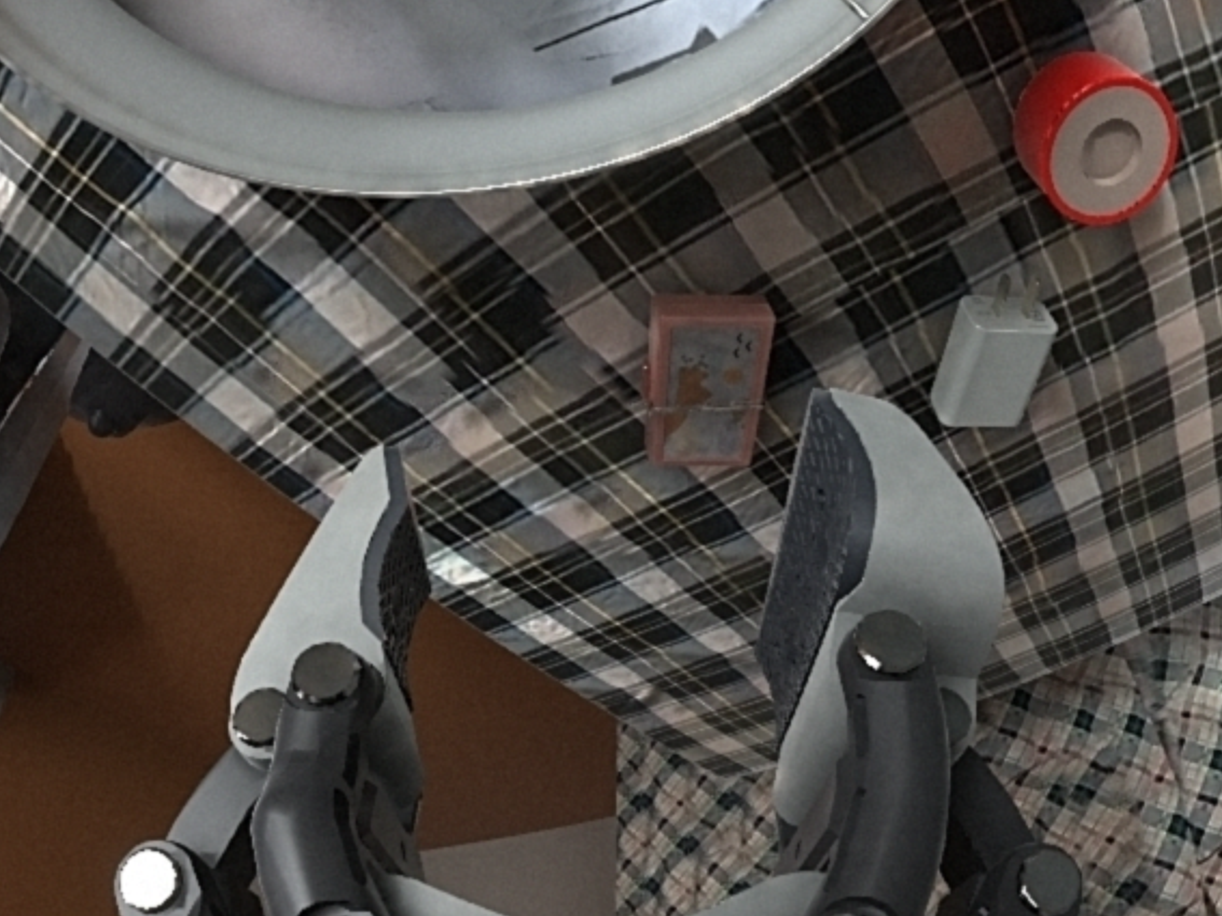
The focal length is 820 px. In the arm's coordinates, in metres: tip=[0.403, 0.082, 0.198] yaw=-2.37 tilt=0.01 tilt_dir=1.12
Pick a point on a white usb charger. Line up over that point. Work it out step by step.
White usb charger: at (1001, 354)
Spot straight below the gripper: (598, 111)
Gap right in the picture ≈ 0.143 m
Gap up in the picture ≈ -0.078 m
Picture right, in the arm's axes = (cos(yaw), sin(yaw)) = (cos(-2.37), sin(-2.37)) = (-0.717, -0.697)
Picture up, in the arm's axes = (-sin(yaw), cos(yaw)) = (0.697, -0.717)
Move = gap right * picture right + gap up * picture up = 0.143 * (-0.717, -0.697) + (-0.078) * (0.697, -0.717) = (-0.157, -0.044) m
Target = tip + move = (0.403, 0.082) + (-0.157, -0.044) = (0.246, 0.038) m
Length of the move = sqrt((-0.157)^2 + (-0.044)^2) = 0.163 m
Lined up already (within 0.02 m)? 0.163 >= 0.02, so no
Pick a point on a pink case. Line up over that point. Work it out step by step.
Pink case: at (690, 332)
Spot straight below the gripper: (598, 111)
Gap right in the picture ≈ 0.029 m
Gap up in the picture ≈ -0.075 m
Picture right, in the arm's axes = (cos(yaw), sin(yaw)) = (cos(-2.37), sin(-2.37)) = (-0.717, -0.697)
Picture up, in the arm's axes = (-sin(yaw), cos(yaw)) = (0.697, -0.717)
Move = gap right * picture right + gap up * picture up = 0.029 * (-0.717, -0.697) + (-0.075) * (0.697, -0.717) = (-0.073, 0.034) m
Target = tip + move = (0.403, 0.082) + (-0.073, 0.034) = (0.330, 0.116) m
Length of the move = sqrt((-0.073)^2 + 0.034^2) = 0.081 m
Lined up already (within 0.02 m)? 0.081 >= 0.02, so no
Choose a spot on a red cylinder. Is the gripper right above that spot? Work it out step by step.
Red cylinder: at (1100, 121)
Spot straight below the gripper: (598, 111)
Gap right in the picture ≈ 0.153 m
Gap up in the picture ≈ 0.016 m
Picture right, in the arm's axes = (cos(yaw), sin(yaw)) = (cos(-2.37), sin(-2.37)) = (-0.717, -0.697)
Picture up, in the arm's axes = (-sin(yaw), cos(yaw)) = (0.697, -0.717)
Move = gap right * picture right + gap up * picture up = 0.153 * (-0.717, -0.697) + 0.016 * (0.697, -0.717) = (-0.099, -0.118) m
Target = tip + move = (0.403, 0.082) + (-0.099, -0.118) = (0.304, -0.036) m
Length of the move = sqrt((-0.099)^2 + (-0.118)^2) = 0.154 m
Lined up (within 0.02 m)? 0.154 >= 0.02, so no
